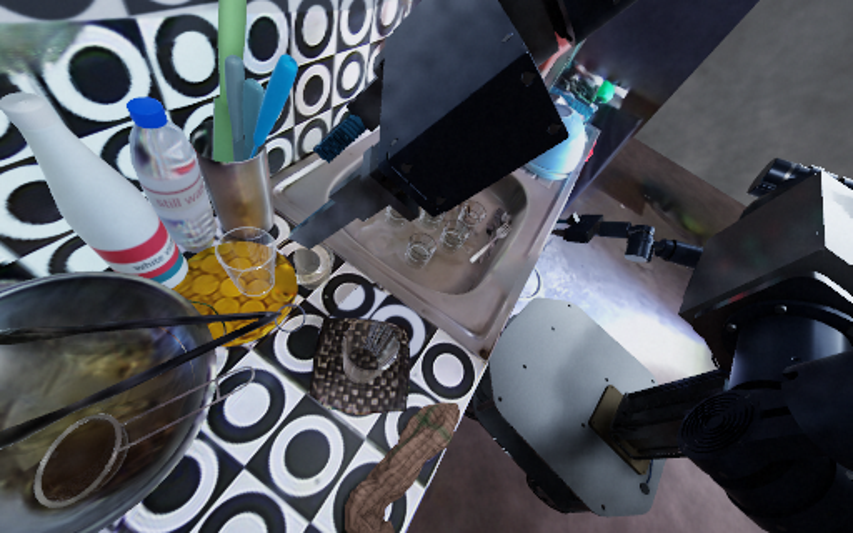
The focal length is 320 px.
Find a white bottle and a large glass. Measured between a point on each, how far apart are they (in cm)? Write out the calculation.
White bottle: at (134, 225), depth ≈ 35.2 cm
Large glass: at (364, 340), depth ≈ 46.3 cm
Offset across the image ≈ 27.3 cm
Depth offset = 46.3 − 35.2 = 11.1 cm
Total distance = √(offset across the image² + depth offset²) = √(27.3² + 11.1²) = 29.5 cm
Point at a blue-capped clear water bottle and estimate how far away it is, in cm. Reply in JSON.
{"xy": [179, 174], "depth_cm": 37.6}
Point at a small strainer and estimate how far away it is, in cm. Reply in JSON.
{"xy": [59, 480], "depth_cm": 31.9}
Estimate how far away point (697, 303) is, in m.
0.537
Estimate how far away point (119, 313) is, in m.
0.385
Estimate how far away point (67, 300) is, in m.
0.355
